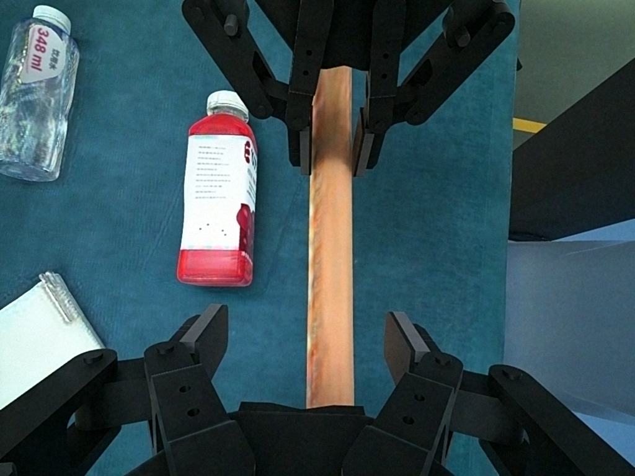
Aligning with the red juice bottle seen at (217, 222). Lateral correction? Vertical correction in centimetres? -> left by 8.1 cm, up by 2.6 cm
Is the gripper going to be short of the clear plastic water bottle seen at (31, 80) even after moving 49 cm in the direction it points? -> nope
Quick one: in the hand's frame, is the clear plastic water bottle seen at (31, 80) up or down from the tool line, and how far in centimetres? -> up by 15.6 cm
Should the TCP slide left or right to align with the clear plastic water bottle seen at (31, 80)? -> left
